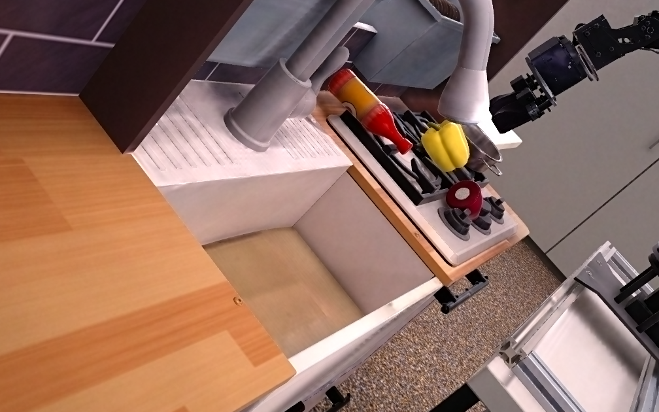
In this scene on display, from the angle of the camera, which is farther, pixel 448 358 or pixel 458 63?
pixel 448 358

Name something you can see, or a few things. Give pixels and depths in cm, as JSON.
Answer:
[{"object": "faucet", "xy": [467, 78], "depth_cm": 59.9}, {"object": "yellow fruit", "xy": [446, 154], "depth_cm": 89.8}, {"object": "stove knob", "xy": [454, 214], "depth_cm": 84.1}, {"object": "tap lever", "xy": [331, 67], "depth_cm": 68.3}]

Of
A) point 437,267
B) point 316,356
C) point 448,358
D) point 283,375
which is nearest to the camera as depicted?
point 283,375

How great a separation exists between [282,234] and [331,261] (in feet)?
0.21

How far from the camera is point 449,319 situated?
80.67 inches

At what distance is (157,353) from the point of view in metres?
0.41

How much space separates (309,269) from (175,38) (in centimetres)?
36.2

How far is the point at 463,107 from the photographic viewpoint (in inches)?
23.69

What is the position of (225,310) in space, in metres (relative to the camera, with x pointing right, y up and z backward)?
(-0.065, -0.066, -0.478)

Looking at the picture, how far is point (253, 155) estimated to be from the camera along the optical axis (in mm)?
659

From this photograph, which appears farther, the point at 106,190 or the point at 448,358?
the point at 448,358

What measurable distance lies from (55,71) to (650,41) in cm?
55.5

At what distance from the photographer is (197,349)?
1.424 feet

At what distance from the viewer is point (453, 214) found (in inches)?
33.16

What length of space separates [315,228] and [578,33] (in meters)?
0.34

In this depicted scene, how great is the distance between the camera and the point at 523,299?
257.7cm

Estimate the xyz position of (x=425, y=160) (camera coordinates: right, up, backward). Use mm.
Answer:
(114, 54, -891)

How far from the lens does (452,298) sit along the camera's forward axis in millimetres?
869
